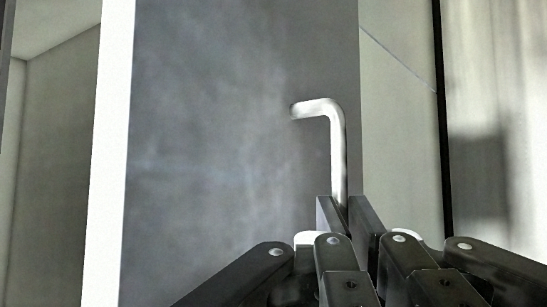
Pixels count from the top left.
From the spot at pixel <322, 303>, how far is the spot at pixel <18, 92> (mm)? Format: JSON
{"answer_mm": 559}

Estimate the distance that separates the spot at pixel <355, 247> and the spot at pixel <126, 59>. (in mm) Format: JSON
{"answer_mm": 107}

The spot at pixel <373, 211> closer than 100 millimetres to the lens? Format: JSON
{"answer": false}

